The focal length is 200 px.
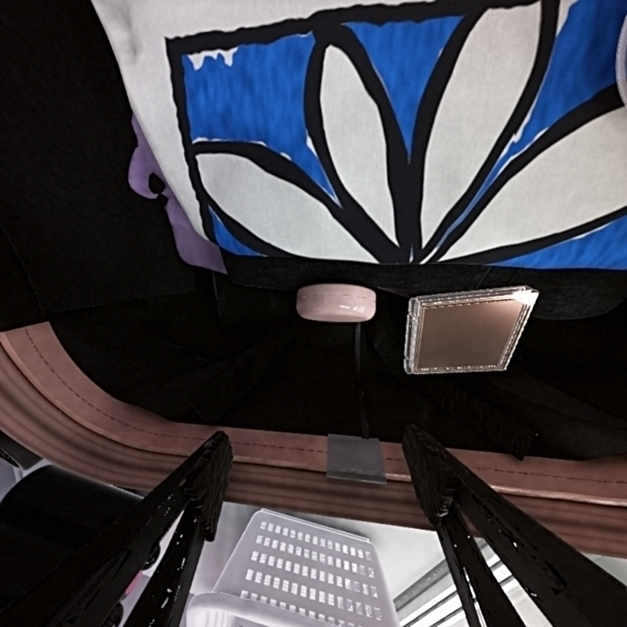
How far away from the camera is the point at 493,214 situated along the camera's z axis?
3.11 inches

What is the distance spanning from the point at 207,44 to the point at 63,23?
4.74 inches

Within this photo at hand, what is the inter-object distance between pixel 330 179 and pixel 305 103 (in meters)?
0.027

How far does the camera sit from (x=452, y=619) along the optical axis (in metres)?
0.308

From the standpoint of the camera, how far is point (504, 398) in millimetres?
132

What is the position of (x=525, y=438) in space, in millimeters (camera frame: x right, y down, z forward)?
(123, 72, 113)

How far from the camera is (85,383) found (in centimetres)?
13.0

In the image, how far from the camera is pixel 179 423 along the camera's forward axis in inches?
5.30

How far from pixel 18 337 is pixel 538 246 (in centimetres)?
26.7

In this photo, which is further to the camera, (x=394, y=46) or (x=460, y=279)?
(x=460, y=279)

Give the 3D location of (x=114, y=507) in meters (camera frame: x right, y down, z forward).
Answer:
(-0.300, 0.292, 0.295)

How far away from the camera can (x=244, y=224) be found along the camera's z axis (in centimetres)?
9.2

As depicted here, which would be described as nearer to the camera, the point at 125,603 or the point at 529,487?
the point at 529,487

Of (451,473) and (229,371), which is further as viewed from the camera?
(229,371)

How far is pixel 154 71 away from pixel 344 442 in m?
0.196

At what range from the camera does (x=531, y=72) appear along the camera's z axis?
0.212ft

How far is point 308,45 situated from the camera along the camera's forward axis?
69 mm

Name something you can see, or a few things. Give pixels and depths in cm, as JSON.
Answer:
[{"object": "pink round cosmetic compact", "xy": [309, 307], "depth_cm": 12.5}, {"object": "brown square cosmetic compact", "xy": [458, 334], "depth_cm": 13.2}]
